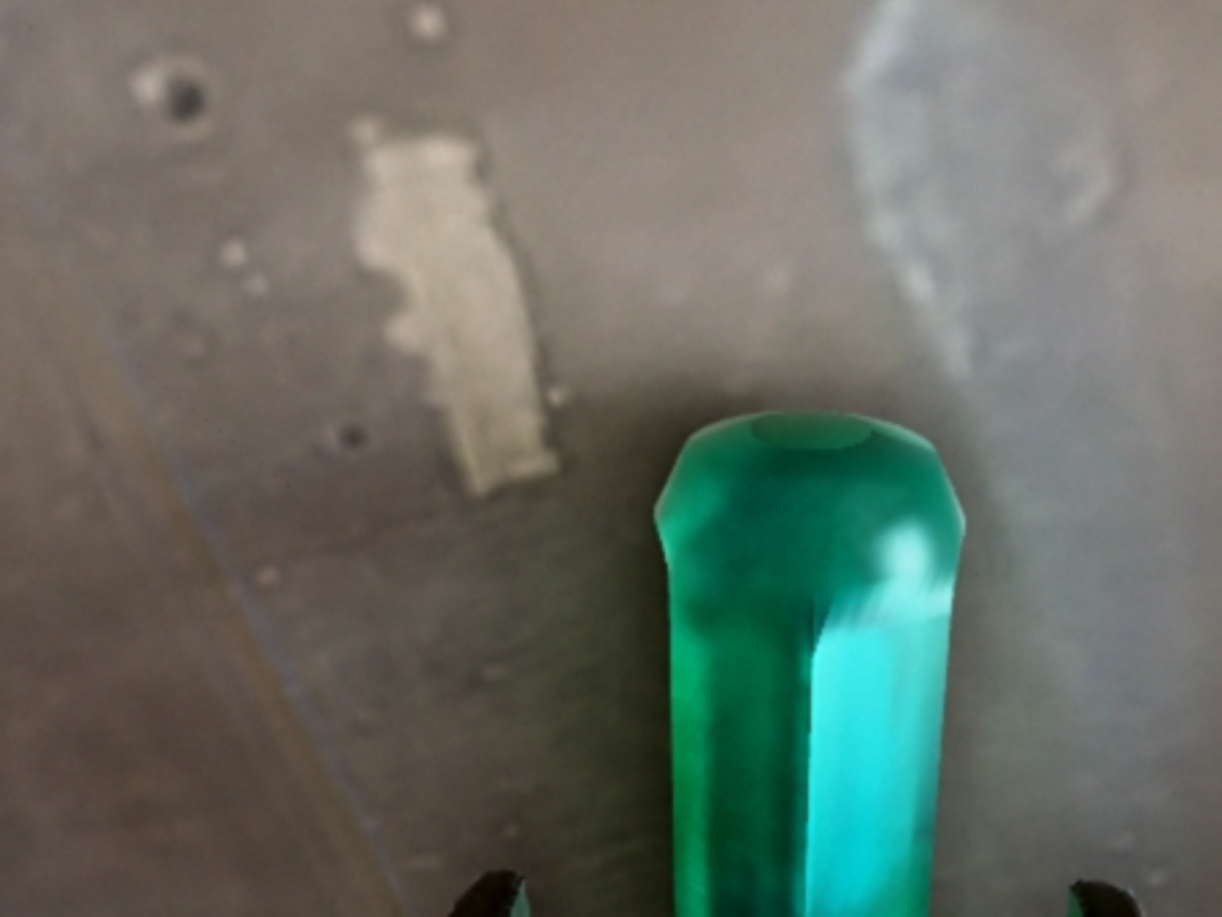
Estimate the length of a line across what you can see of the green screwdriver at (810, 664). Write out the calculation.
Physical size ≈ 2.2 cm
Edges: (671, 664), (946, 664)
Size in the image = 946 - 671 = 275 px
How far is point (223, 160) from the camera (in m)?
0.092
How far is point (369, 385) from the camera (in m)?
0.097
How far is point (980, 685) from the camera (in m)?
0.101
